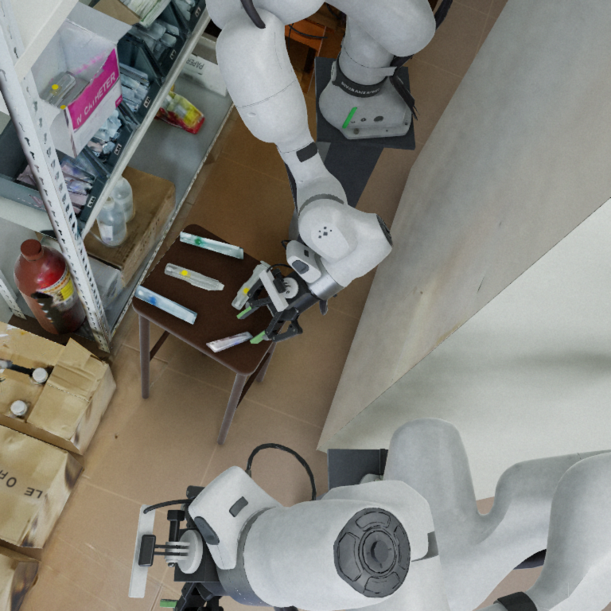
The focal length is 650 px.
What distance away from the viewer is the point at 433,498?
849 millimetres

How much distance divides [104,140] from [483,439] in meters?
1.047

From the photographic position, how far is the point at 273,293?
118.3cm

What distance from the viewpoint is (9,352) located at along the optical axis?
5.633 feet

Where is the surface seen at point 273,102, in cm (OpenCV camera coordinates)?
(-5.0, -31.7, 101.3)

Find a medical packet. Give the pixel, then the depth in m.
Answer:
(216, 344), 1.294 m

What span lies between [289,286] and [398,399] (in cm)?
36.1

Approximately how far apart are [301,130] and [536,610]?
824mm

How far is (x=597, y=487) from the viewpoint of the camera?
2.002 feet

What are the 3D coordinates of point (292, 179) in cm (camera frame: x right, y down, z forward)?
(-2.5, -24.4, 125.6)

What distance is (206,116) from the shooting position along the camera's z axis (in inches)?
91.85

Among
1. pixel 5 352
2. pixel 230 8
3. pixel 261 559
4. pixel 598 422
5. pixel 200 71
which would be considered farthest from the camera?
pixel 200 71

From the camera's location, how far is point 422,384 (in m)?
1.248

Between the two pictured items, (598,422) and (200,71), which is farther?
(200,71)

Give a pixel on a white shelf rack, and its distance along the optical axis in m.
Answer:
[27, 31], 0.889 m

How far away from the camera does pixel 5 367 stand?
1702 mm

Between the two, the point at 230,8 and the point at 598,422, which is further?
the point at 598,422

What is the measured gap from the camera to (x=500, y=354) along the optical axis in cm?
102.6

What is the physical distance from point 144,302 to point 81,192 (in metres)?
0.265
